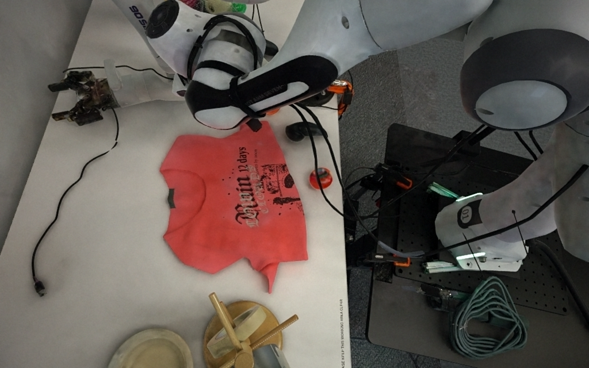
(1) From the camera's point of view, is pixel (467,175) or pixel (267,363) farther away?
[A] pixel (267,363)
[B] pixel (467,175)
Solution: [B]
(2) Which one is closer to the lens, pixel (578,166) or pixel (27,194), in this image?
[A] pixel (578,166)
[B] pixel (27,194)
Solution: [A]
(3) what is distance of pixel (180,62) to the camera
[A] 0.511 meters
[B] 0.816 meters
[C] 1.303 meters
[D] 2.081 meters
Solution: [A]
(4) Taking depth into account, what's the distance between pixel (467,175) and pixel (20,307)?
[A] 1.122 meters
[B] 0.579 meters
Solution: [A]
(5) How far away does pixel (20,307) sit from the point where this was shot?
[A] 0.645 meters
[B] 0.377 meters
[C] 0.220 meters
Solution: [A]
